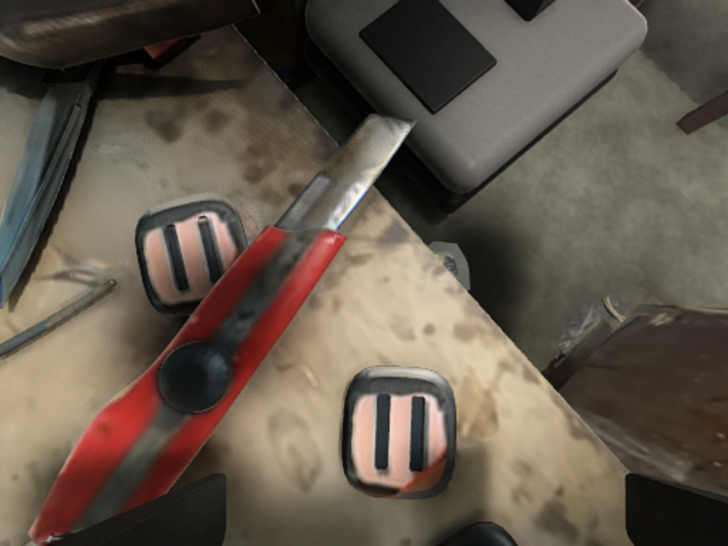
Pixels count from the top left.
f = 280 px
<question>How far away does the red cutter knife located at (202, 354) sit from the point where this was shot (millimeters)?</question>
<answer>It's about 87 mm away.</answer>
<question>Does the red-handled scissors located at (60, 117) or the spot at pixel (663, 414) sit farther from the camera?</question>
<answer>The spot at pixel (663, 414) is further.</answer>
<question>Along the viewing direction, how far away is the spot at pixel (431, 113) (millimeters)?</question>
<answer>Its depth is about 477 mm.</answer>
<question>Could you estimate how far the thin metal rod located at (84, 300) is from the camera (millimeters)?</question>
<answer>Around 106 mm.</answer>
